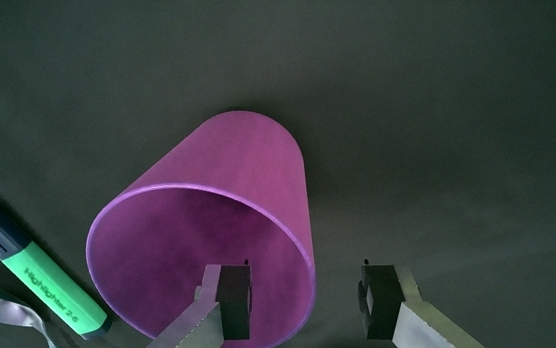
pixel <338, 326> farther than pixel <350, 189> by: 5.4 centimetres
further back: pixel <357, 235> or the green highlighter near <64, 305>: The green highlighter near <64, 305>
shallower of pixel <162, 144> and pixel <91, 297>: Pixel <162, 144>
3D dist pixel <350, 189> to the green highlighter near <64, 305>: 20.1 centimetres
